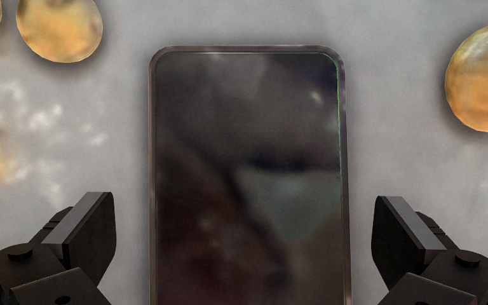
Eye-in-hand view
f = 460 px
Which is closest to the gripper fingers — the black phone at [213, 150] or the surface at [401, 166]?
The black phone

What lateral offset do the fingertips have to make up to be aligned with the surface at [124, 14] (centimetres)?
4.8 cm to the left

The surface at [124, 14]: still ahead of the fingertips after they advance 7.2 cm in the direction they face? Write 1 for yes and 0 for no.
0

